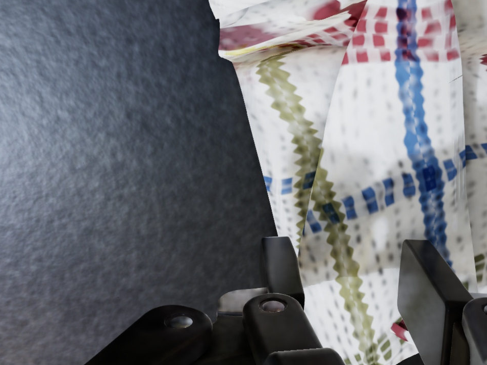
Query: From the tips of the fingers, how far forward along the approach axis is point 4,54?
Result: 4.5 centimeters
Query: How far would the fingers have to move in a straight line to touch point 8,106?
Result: 12.1 centimeters
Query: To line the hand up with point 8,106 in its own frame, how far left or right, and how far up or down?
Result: 10.6 centimeters to the left, 3.8 centimeters up
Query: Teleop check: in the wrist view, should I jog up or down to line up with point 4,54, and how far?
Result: 5.5 centimeters up
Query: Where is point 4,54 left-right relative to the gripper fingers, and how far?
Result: 10.6 centimeters to the left
